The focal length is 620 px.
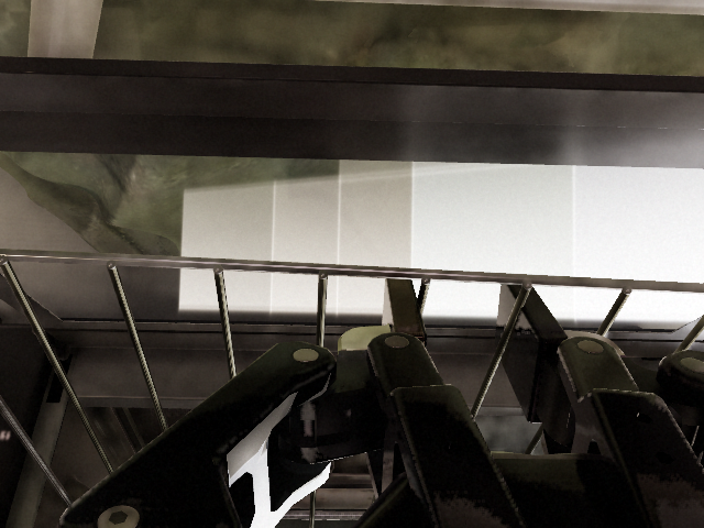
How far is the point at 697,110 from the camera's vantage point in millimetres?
114

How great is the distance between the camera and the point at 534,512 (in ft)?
0.28

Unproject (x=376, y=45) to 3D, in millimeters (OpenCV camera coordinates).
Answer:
(7, -60, 170)

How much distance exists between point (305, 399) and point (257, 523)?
0.072ft

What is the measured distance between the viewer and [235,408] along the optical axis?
0.10m

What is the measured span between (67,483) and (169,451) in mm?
204

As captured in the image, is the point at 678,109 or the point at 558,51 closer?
the point at 678,109

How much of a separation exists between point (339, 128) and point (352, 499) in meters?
0.27

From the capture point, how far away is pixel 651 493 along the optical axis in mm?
80

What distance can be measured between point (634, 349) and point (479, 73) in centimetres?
19.6

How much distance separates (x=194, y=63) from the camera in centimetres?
10.9

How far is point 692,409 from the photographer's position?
11.6cm

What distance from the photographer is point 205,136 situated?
0.12 metres

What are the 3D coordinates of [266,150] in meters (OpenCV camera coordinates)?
(-0.018, -0.024, 0.128)

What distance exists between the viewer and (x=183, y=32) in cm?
14.9

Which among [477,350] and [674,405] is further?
[477,350]

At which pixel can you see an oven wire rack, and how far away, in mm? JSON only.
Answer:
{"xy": [301, 267], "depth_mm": 141}

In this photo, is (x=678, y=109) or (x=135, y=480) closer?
(x=135, y=480)
